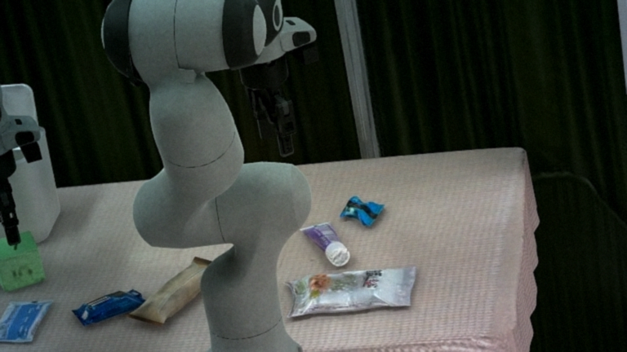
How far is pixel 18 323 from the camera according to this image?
3732 mm

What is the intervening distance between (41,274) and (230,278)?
2.215 feet

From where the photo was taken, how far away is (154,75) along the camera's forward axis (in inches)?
119.59

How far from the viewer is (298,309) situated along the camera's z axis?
364.7cm

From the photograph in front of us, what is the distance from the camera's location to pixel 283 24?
3535 mm

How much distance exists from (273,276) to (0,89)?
0.679 m

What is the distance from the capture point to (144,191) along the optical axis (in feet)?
10.671

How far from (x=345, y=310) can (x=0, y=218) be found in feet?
2.156

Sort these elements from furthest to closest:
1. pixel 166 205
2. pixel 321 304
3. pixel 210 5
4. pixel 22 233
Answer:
1. pixel 22 233
2. pixel 321 304
3. pixel 166 205
4. pixel 210 5

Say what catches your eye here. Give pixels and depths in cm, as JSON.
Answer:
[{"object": "small blue snack wrapper", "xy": [366, 216], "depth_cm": 386.5}, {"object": "blue snack pack", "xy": [118, 302], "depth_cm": 372.1}, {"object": "white snack bag", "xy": [350, 296], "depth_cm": 362.4}, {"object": "beige snack wrapper", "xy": [158, 302], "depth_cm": 369.5}]

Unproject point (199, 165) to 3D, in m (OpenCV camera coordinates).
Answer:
(-0.153, -0.015, 3.083)

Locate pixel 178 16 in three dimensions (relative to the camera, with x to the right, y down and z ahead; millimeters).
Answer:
(-177, -209, 3003)

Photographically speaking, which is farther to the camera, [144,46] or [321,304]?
[321,304]

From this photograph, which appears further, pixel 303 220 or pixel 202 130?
pixel 303 220

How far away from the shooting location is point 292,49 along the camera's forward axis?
139.58 inches

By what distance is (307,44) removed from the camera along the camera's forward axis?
3561mm

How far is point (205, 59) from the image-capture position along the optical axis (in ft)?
9.891

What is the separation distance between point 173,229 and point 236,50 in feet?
1.136
